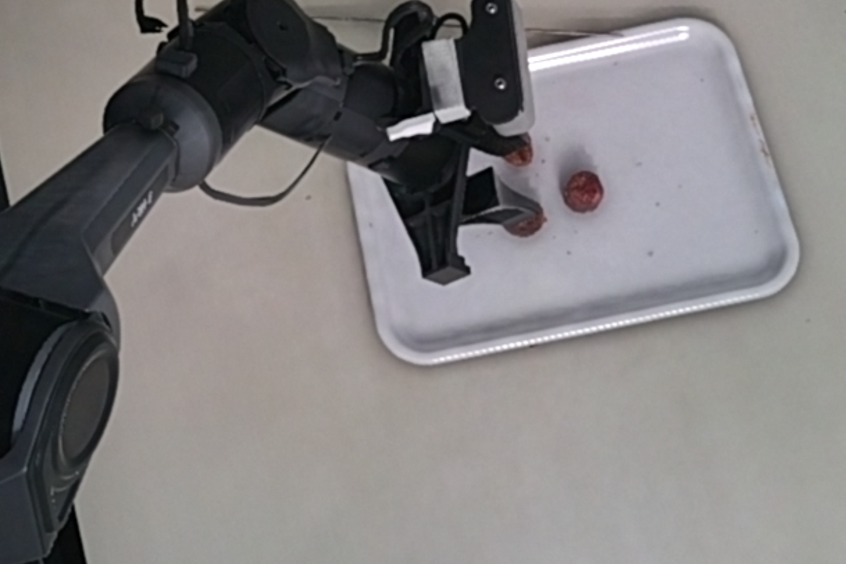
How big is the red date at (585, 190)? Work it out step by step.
Real size ≈ 2.7 cm
Edge pixels: (568, 208), (598, 177)
Size in pixels = √((598 − 568)² + (208 − 177)²) = 43 px
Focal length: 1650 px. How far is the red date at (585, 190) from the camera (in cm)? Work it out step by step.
Depth = focal length × real size ÷ size in pixels = 1650 × 2.7 ÷ 43 = 103.6 cm
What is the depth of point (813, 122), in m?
1.042
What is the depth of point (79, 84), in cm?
113.5
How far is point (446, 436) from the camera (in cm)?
98.1
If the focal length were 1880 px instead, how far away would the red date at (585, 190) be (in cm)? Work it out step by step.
Depth = focal length × real size ÷ size in pixels = 1880 × 2.7 ÷ 43 = 118.0 cm
